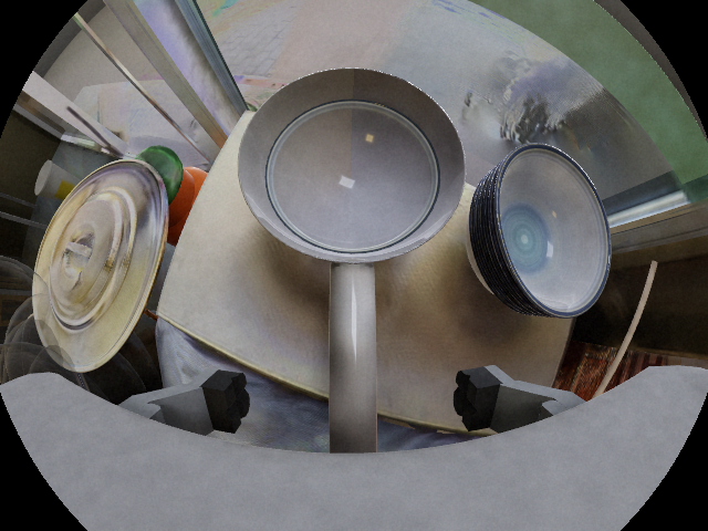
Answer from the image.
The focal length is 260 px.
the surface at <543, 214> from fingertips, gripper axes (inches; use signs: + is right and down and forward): 9.9, -4.1, 7.5
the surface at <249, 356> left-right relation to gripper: left
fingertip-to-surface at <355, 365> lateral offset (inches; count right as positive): 0.1
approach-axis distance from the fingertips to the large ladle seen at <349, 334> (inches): 3.6
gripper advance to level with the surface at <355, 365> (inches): 3.2
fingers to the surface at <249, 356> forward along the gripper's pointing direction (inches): 8.7
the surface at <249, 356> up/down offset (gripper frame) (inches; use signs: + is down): 3.4
